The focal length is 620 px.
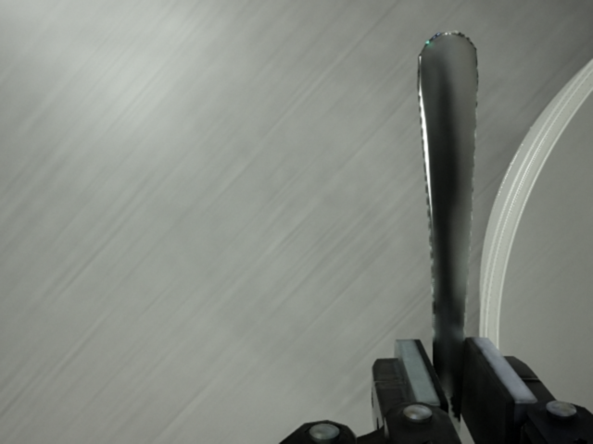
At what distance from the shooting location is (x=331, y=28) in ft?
0.81

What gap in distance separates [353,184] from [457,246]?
11.4 cm

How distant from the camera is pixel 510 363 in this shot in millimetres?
148

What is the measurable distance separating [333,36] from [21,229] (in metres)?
0.15

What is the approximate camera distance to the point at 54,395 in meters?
0.28

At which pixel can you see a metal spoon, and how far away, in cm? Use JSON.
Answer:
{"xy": [442, 174], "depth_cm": 14.6}

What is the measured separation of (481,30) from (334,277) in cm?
11.7

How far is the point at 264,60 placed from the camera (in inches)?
9.76

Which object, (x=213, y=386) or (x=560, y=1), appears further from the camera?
(x=213, y=386)

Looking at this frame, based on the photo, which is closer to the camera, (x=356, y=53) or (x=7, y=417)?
(x=356, y=53)

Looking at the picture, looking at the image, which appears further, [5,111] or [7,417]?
[7,417]

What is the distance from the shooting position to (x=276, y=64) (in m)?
0.25

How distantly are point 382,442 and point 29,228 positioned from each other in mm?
197

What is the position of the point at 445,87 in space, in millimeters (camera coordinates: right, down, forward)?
(35, -32, 144)

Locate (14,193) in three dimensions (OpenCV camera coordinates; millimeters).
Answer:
(-118, -12, 257)

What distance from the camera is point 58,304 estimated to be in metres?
0.27

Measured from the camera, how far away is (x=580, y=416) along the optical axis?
0.12m

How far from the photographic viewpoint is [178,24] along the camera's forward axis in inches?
9.65
